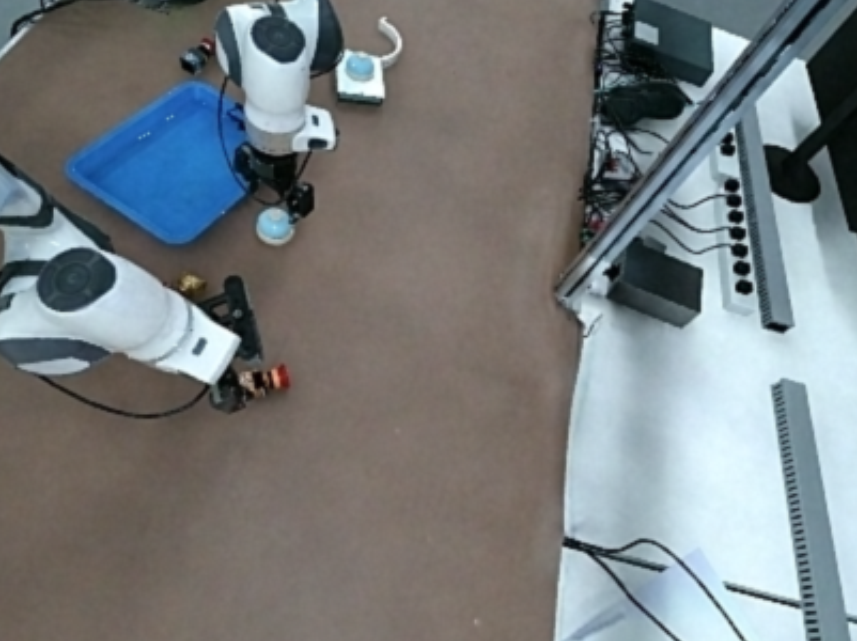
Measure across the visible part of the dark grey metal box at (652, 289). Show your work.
Real span ≈ 13.2 cm
Edge pixels: (643, 314), (667, 254)
Span in pixels = √((667 - 643)² + (314 - 254)²) = 65 px
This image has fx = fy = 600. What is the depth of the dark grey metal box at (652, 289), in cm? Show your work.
Distance from the camera = focal length × real span / span in pixels = 600 × 13.2 / 65 = 121.8 cm
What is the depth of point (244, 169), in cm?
102.1
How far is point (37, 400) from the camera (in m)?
0.858
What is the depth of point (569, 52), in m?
1.602
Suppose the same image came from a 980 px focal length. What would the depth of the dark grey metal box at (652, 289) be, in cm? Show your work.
Distance from the camera = focal length × real span / span in pixels = 980 × 13.2 / 65 = 199.0 cm
